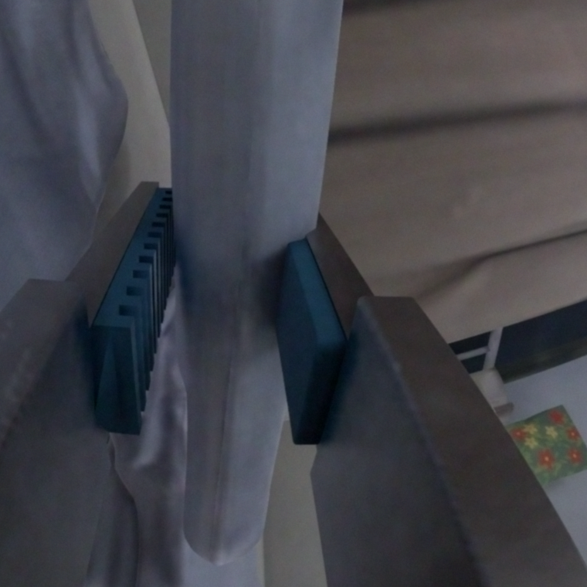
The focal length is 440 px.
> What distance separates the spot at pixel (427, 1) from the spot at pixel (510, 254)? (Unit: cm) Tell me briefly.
The spot at pixel (427, 1) and the spot at pixel (510, 254) are 58.9 cm apart.
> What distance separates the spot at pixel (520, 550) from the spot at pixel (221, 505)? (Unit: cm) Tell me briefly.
The spot at pixel (520, 550) and the spot at pixel (221, 505) are 8.9 cm apart.
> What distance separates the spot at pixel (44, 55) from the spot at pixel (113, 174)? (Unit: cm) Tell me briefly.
The spot at pixel (44, 55) and the spot at pixel (113, 174) are 14.2 cm apart.
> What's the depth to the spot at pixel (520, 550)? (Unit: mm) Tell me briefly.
Looking through the camera, the spot at pixel (520, 550) is about 19 mm away.
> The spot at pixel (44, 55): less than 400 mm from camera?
Yes
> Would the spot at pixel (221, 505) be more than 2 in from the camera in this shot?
Yes
